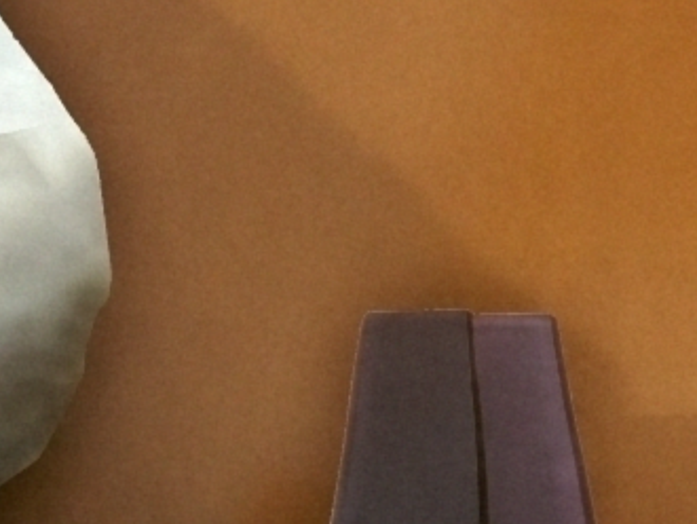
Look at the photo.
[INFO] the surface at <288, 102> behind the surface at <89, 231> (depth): 4.5 centimeters
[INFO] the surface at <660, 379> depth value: 11.0 centimeters
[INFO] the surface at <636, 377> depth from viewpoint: 11.0 centimeters
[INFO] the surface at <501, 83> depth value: 11.8 centimeters
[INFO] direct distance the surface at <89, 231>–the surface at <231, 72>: 4.8 centimeters
